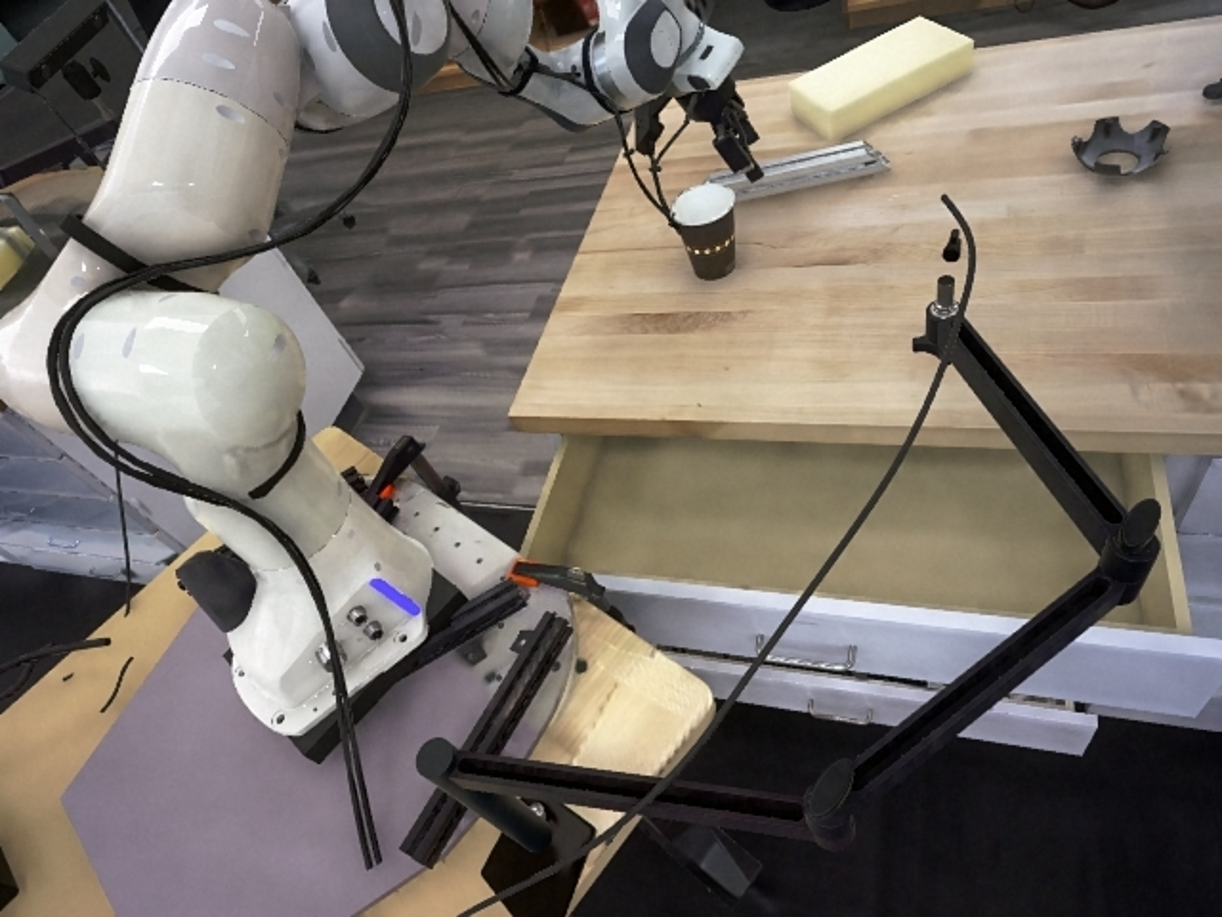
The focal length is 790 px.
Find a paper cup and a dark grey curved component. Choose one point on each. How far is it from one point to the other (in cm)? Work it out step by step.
Paper cup: pixel (707, 230), depth: about 104.4 cm
Dark grey curved component: pixel (1140, 148), depth: about 103.8 cm
Gap across the image: about 58.1 cm
Depth gap = 104.4 - 103.8 = 0.6 cm
Distance = sqrt(gap across the image^2 + depth gap^2) = sqrt(58.1^2 + 0.6^2) = 58.1 cm
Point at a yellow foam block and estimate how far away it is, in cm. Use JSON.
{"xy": [923, 62], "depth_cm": 122.2}
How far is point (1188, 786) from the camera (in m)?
1.335
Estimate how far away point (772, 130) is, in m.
1.313
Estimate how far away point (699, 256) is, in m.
1.088
